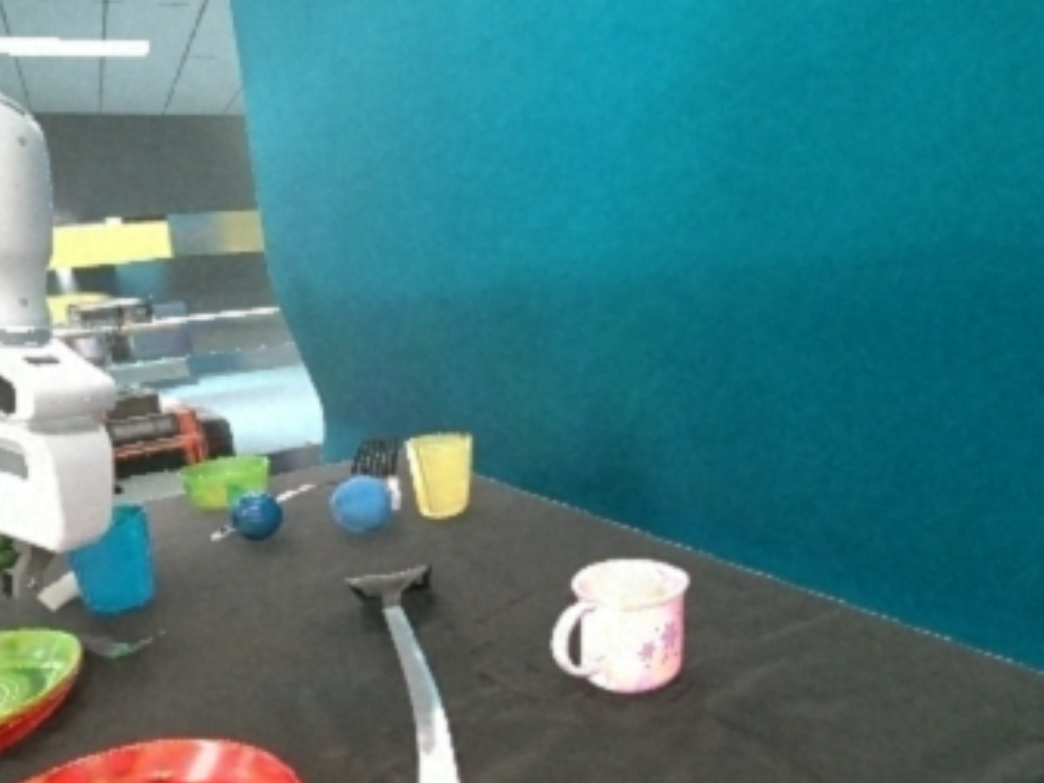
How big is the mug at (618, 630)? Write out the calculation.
Actual size ≈ 9.0 cm
Endpoints: (612, 689), (626, 559)
Size in pixels = √((626 - 612)² + (689 - 559)²) = 131 px
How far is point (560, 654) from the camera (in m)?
0.486
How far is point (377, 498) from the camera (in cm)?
87.7
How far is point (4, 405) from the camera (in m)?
0.440
